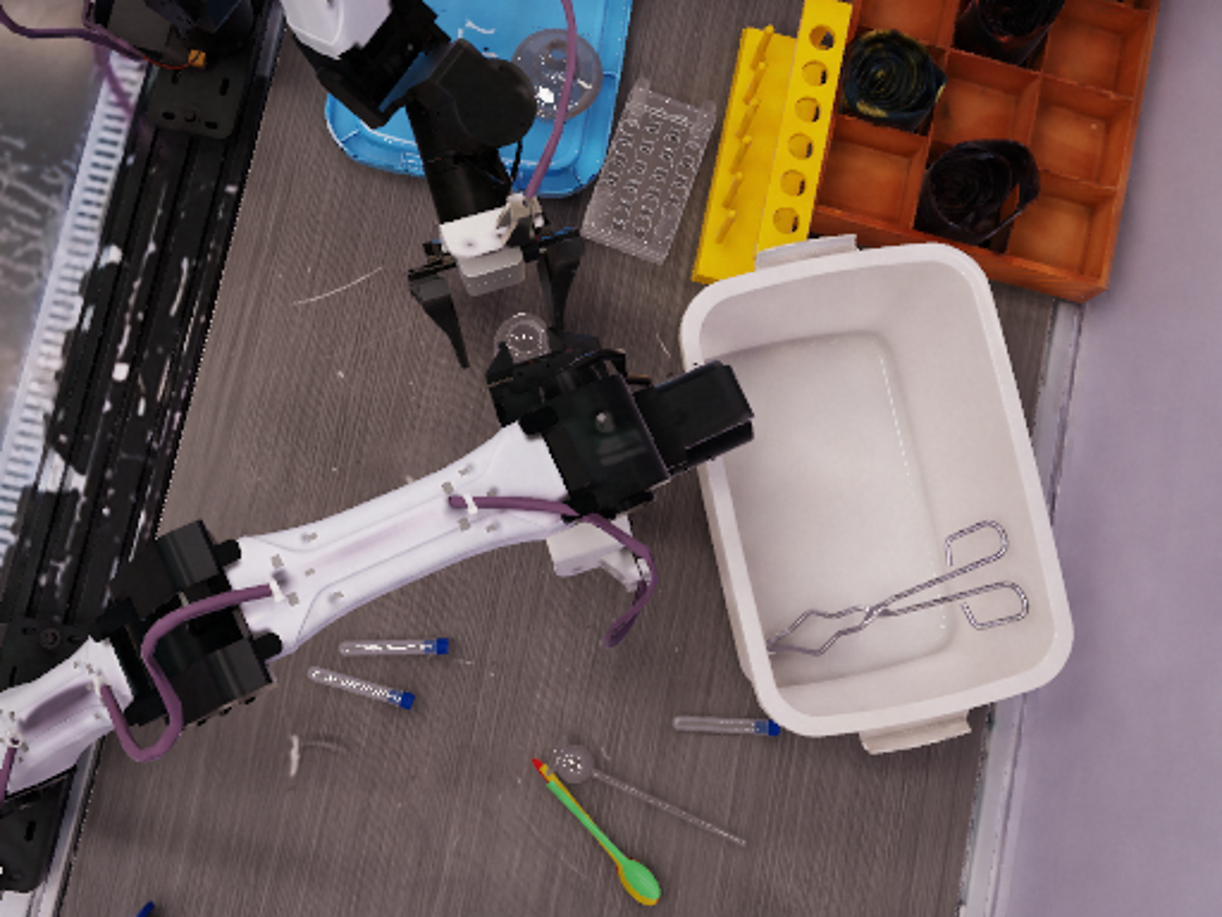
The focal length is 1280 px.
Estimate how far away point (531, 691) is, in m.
1.042
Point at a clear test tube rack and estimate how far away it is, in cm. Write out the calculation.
Pixel: (621, 177)
Edge pixels: (620, 250), (674, 100)
Size in the image = √((674 - 620)² + (250 - 100)²) = 159 px
Physical size ≈ 13.6 cm
Distance from the camera = focal length × physical size / size in the image = 1280 × 13.6 / 159 = 109.5 cm
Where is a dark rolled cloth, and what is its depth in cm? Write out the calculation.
Pixel: (889, 56)
Edge pixels: (879, 123), (904, 31)
Size in the image = √((904 - 879)² + (123 - 31)²) = 95 px
Physical size ≈ 8.1 cm
Distance from the camera = focal length × physical size / size in the image = 1280 × 8.1 / 95 = 109.1 cm
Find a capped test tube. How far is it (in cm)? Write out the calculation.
Pixel: (731, 727)
Edge pixels: (673, 722), (768, 727)
Size in the image = √((768 - 673)² + (727 - 722)²) = 95 px
Physical size ≈ 7.8 cm
Distance from the camera = focal length × physical size / size in the image = 1280 × 7.8 / 95 = 105.1 cm
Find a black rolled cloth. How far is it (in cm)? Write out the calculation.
Pixel: (967, 180)
Edge pixels: (923, 174), (1031, 202)
Size in the image = √((1031 - 923)² + (202 - 174)²) = 112 px
Physical size ≈ 9.5 cm
Distance from the camera = focal length × physical size / size in the image = 1280 × 9.5 / 112 = 108.6 cm
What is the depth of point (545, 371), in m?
0.867
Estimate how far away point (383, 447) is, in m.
1.059
